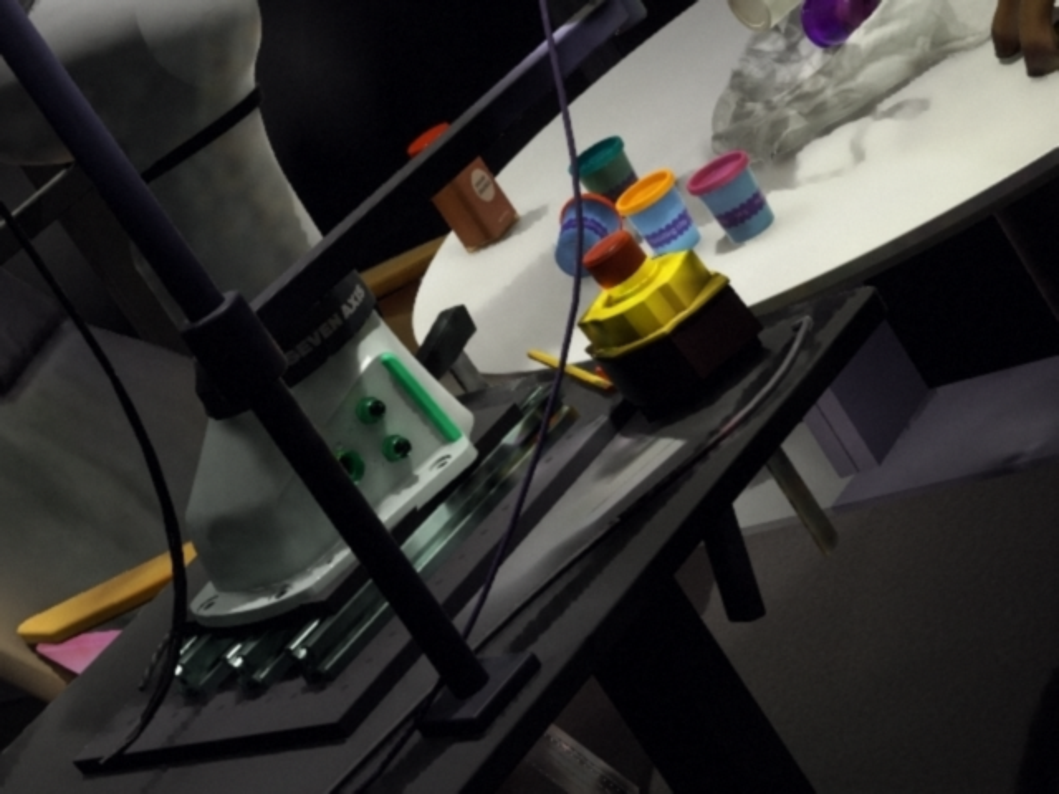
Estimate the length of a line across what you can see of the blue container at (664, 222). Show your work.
Real size ≈ 4.0 cm
Edge pixels: (645, 241), (689, 212)
Apparent size = sqrt((689 - 645)^2 + (241 - 212)^2) = 53 px
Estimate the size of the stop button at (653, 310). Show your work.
Real size ≈ 11.8 cm
Edge pixels: (599, 243), (716, 387)
Apparent size = sqrt((716 - 599)^2 + (387 - 243)^2) = 186 px
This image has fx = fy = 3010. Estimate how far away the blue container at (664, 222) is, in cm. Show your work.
Distance from the camera = focal length * real size / apparent size = 3010 * 4.0 / 53 = 227.2 cm
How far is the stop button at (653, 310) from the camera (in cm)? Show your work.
Distance from the camera = focal length * real size / apparent size = 3010 * 11.8 / 186 = 191.0 cm
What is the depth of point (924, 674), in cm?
317.1
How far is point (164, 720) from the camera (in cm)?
194.2
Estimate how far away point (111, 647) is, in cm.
218.4
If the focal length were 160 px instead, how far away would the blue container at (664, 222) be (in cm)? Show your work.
Distance from the camera = focal length * real size / apparent size = 160 * 4.0 / 53 = 12.1 cm
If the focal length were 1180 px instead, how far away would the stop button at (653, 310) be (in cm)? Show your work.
Distance from the camera = focal length * real size / apparent size = 1180 * 11.8 / 186 = 74.9 cm
